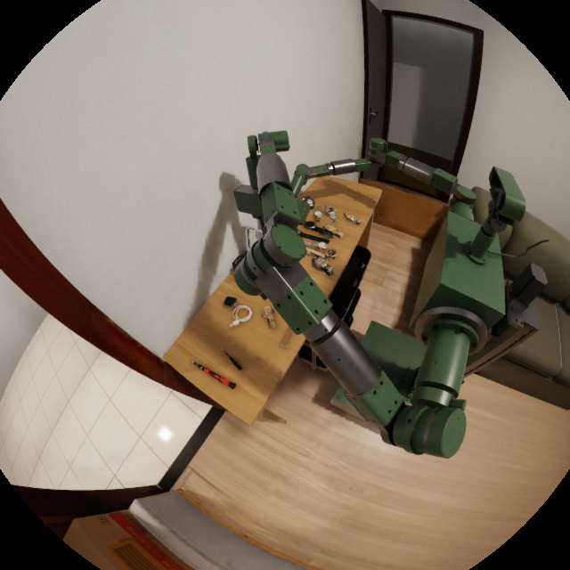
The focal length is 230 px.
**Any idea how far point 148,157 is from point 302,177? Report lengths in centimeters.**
53.3

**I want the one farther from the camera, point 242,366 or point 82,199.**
point 242,366

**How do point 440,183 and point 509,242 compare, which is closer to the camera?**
point 440,183

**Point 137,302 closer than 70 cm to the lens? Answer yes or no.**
yes

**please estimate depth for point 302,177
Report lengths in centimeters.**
77.2

